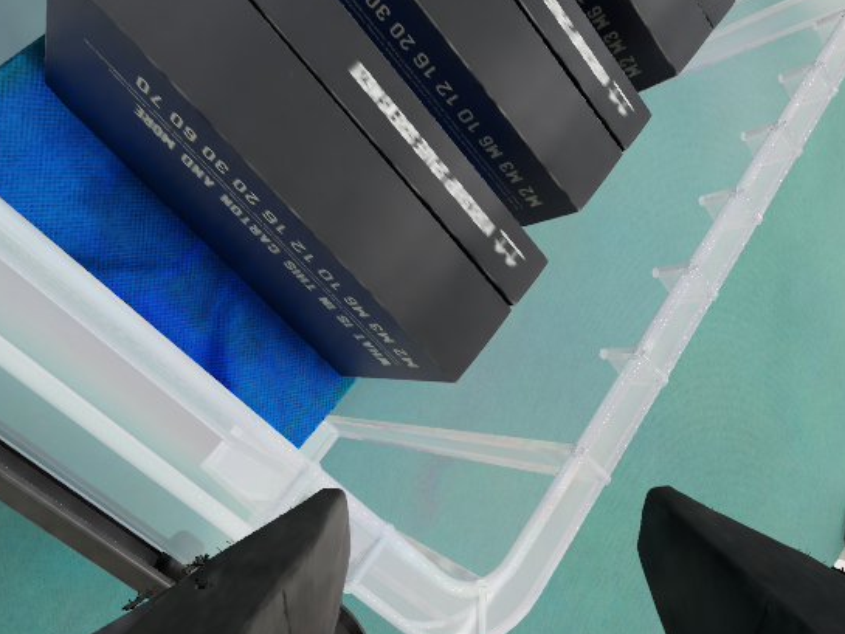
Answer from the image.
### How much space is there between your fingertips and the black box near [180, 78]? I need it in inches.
5

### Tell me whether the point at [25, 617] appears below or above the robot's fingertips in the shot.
below

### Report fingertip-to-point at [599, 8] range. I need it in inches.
9

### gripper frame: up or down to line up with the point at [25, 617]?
down

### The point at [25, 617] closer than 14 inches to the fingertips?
yes

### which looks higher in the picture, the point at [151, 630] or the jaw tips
the jaw tips

